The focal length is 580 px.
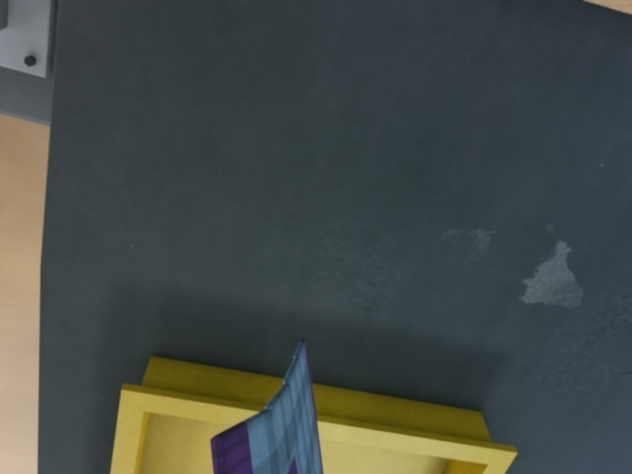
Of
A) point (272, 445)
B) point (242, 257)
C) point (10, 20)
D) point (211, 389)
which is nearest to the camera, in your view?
point (272, 445)

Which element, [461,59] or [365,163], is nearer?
[461,59]

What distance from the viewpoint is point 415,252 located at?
1.719ft

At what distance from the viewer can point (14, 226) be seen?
53.09 inches

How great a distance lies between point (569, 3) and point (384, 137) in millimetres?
164

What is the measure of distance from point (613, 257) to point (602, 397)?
0.182m

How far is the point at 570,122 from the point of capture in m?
0.467

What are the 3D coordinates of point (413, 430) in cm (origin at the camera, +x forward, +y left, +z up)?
(55.8, -9.4, -18.6)

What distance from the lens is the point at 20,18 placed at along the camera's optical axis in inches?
37.61

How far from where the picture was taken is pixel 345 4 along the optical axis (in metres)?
0.417

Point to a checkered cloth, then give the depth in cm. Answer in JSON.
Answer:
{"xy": [247, 449], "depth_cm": 21.9}

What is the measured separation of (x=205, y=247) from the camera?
51.4 centimetres

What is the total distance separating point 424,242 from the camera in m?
0.519

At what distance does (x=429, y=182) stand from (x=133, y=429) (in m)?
0.349

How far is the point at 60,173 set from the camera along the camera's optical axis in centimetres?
47.4

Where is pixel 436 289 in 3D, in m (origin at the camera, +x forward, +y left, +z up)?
(0.545, -0.113, -0.050)

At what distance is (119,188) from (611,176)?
0.414m

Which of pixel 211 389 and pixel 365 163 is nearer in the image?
pixel 365 163
